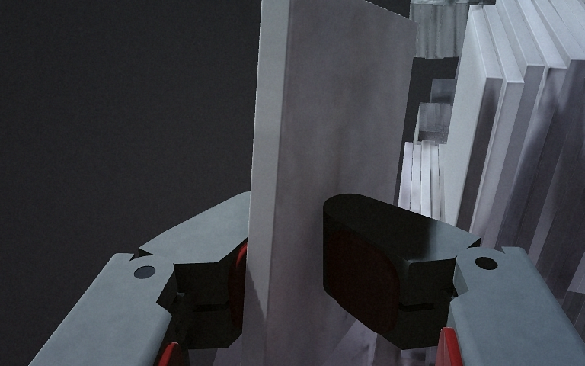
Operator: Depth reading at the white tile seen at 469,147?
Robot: I'd say 0.309 m.
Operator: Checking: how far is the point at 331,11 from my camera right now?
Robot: Somewhere near 0.150 m.
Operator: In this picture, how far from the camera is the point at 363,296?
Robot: It's 0.157 m away.
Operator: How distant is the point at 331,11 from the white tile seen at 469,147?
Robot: It's about 0.191 m.
